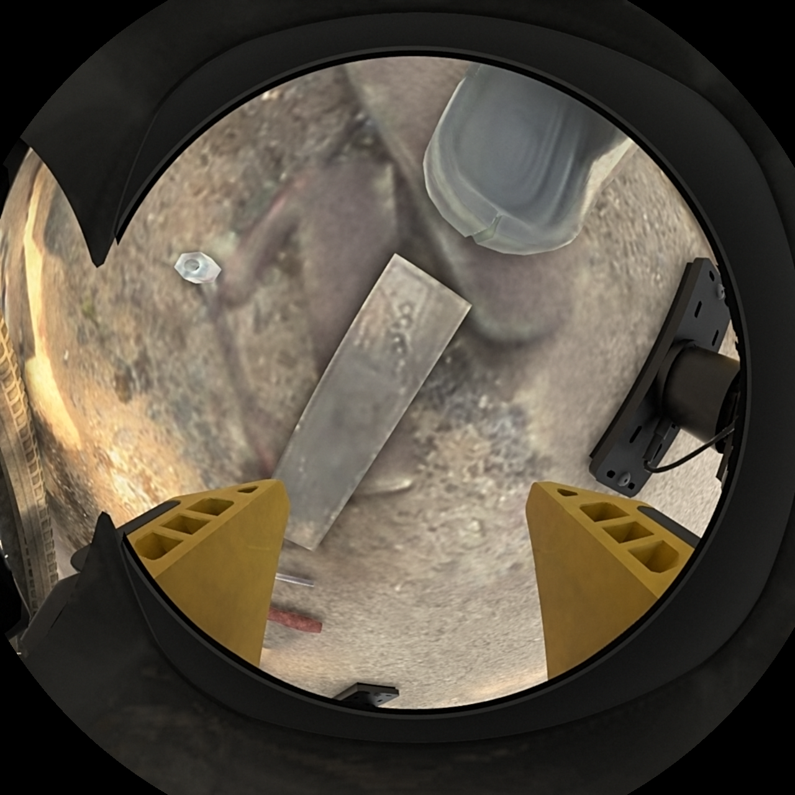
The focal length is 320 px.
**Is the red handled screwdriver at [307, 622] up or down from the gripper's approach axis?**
down

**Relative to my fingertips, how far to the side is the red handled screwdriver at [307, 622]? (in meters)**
left 0.091m

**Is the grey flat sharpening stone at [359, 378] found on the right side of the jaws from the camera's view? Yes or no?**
no

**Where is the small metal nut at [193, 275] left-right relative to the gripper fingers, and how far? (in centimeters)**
left 11.7cm

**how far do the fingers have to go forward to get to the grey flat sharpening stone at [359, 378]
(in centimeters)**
7.6cm

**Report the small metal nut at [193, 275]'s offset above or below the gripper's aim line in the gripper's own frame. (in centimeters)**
up 6.8cm

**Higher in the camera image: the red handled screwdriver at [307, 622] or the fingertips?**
the fingertips

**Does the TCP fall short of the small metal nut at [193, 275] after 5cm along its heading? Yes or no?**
yes

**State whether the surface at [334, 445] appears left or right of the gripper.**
left

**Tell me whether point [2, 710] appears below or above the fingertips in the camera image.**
below

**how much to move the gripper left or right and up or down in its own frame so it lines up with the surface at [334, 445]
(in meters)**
left 0.041m; down 0.032m

